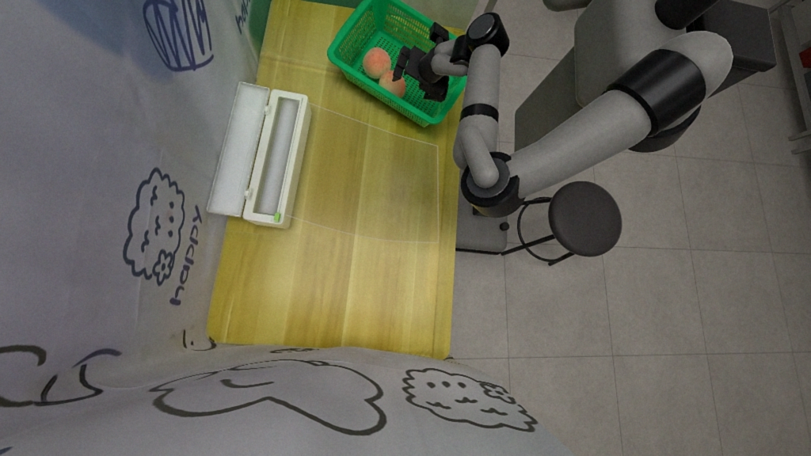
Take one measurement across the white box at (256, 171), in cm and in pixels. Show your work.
Actual span ≈ 34.6 cm
Endpoints: (247, 220), (274, 89)
Span in pixels = √((274 - 247)² + (220 - 89)²) = 134 px
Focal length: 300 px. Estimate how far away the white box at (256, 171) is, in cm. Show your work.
Distance = focal length · actual span / span in pixels = 300 · 34.6 / 134 = 77.5 cm
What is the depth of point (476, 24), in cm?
52.3
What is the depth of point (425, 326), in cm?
79.2
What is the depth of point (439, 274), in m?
0.822
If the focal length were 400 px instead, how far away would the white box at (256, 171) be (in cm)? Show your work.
Distance = focal length · actual span / span in pixels = 400 · 34.6 / 134 = 103.3 cm
